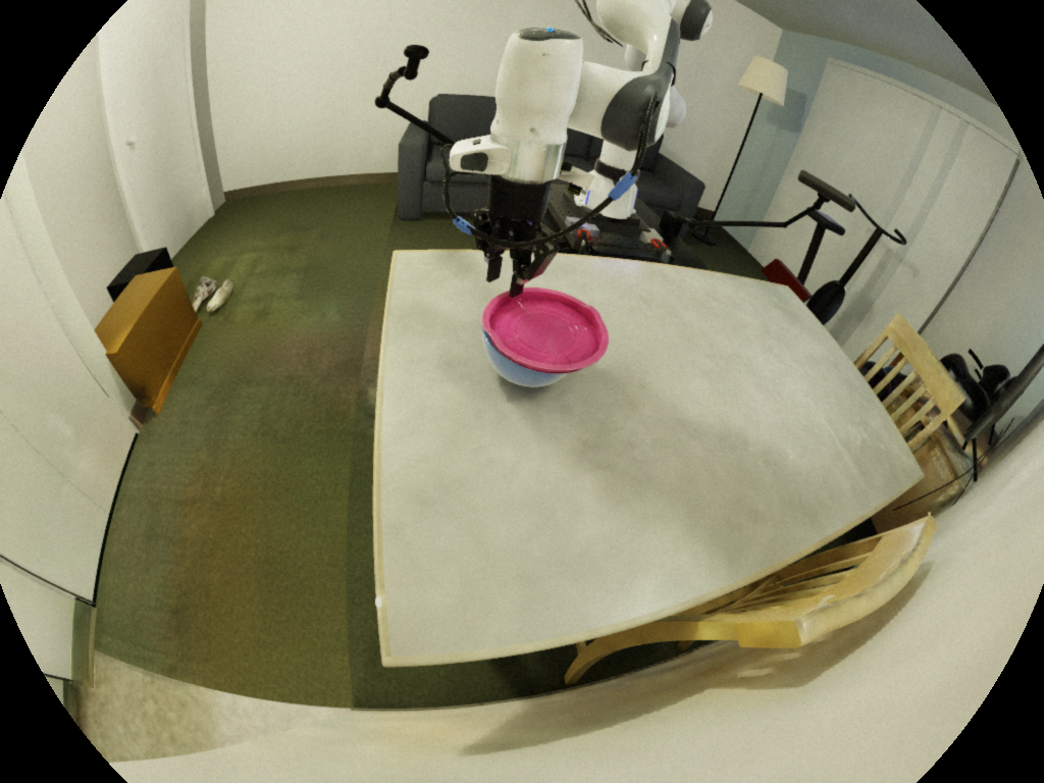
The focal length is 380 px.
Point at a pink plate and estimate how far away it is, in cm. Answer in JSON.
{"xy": [527, 326], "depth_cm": 53.1}
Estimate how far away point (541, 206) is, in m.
0.422
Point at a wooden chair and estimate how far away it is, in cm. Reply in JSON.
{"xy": [873, 587], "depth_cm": 25.4}
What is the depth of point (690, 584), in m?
0.392
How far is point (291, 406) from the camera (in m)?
1.327
